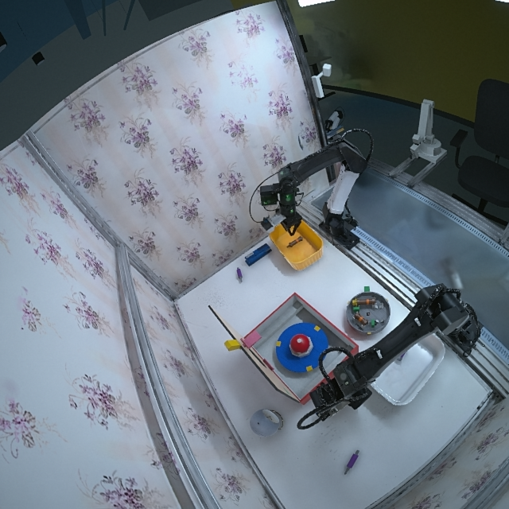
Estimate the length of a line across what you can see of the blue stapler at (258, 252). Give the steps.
Actual span ≈ 12.9 cm
Edge pixels: (245, 262), (269, 246)
Apparent span = sqrt((269 - 245)^2 + (262 - 246)^2) = 29 px
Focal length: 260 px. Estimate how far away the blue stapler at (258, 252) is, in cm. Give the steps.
Depth = focal length * actual span / apparent span = 260 * 12.9 / 29 = 115.7 cm
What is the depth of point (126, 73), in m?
0.651
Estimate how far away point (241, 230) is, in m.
1.262
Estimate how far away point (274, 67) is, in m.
0.872
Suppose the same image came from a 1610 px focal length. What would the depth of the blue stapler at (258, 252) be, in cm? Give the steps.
Depth = focal length * actual span / apparent span = 1610 * 12.9 / 29 = 716.2 cm
